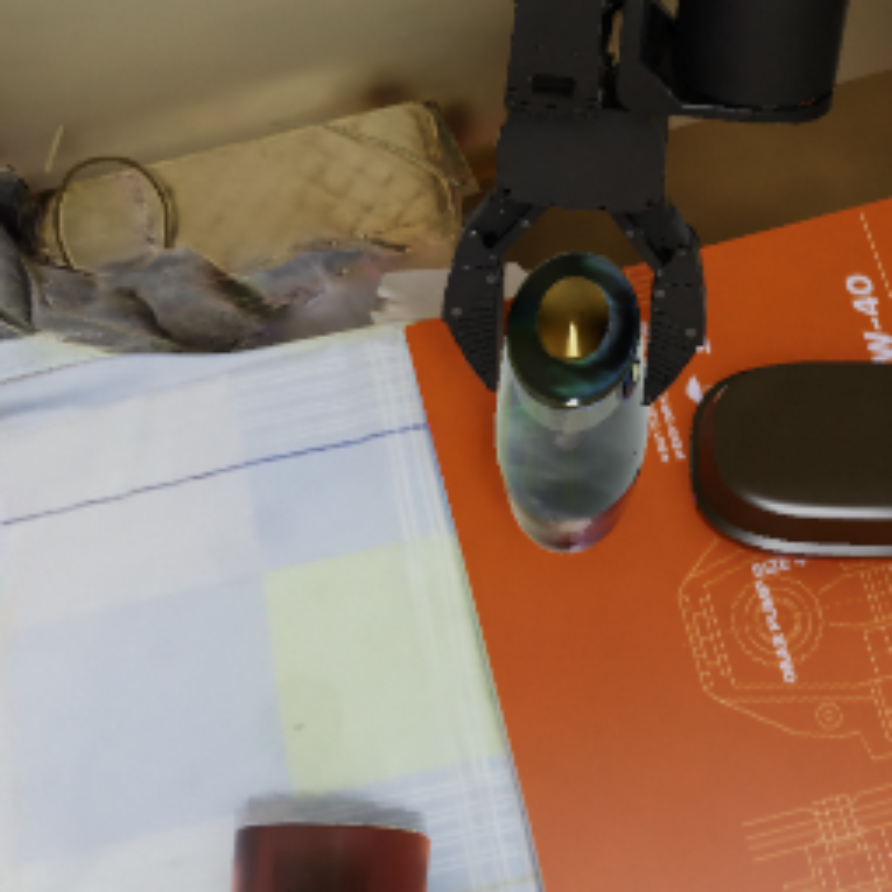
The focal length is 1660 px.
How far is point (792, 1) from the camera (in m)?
0.714
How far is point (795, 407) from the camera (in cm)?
101.8
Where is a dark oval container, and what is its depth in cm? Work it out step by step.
Location: (876, 463)
Opposite edges: (846, 361), (846, 563)
Span in pixels = 563 - 361 = 202 px
Real span ≈ 12.4 cm
Distance from the camera = focal length × real span / span in pixels = 1660 × 12.4 / 202 = 101.9 cm
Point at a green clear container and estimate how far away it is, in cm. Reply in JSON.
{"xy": [578, 386], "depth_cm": 82.4}
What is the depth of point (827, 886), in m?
0.964
